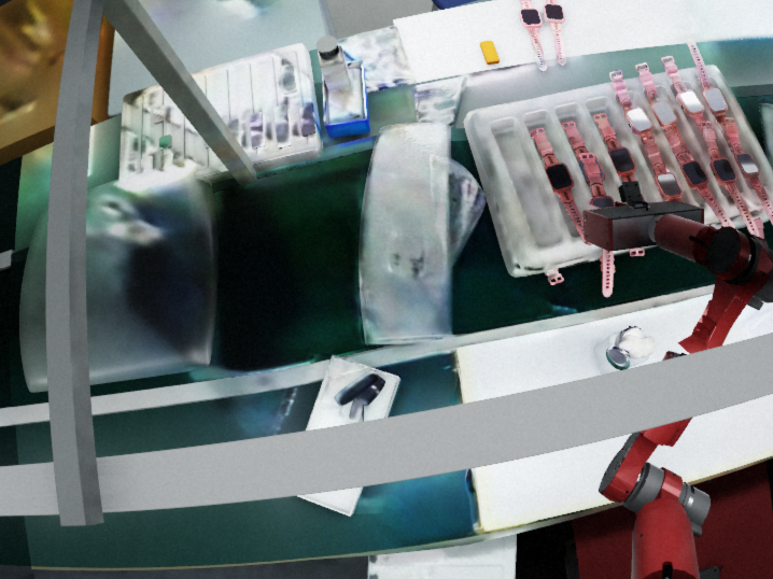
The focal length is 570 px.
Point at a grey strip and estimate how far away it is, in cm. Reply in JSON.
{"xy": [280, 379], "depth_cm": 92.6}
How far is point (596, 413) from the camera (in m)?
0.360
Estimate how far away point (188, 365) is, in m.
0.957
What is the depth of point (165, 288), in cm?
98.1
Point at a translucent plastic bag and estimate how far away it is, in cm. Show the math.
Pixel: (416, 305)
Edges: (359, 229), (469, 239)
Apparent size = √((469 − 359)² + (239 − 229)²) = 110 px
Physical size ≈ 18.8 cm
Distance from the camera = focal length × physical size / apparent size = 570 × 18.8 / 110 = 97.4 cm
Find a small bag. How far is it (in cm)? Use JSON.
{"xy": [438, 94], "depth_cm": 99.9}
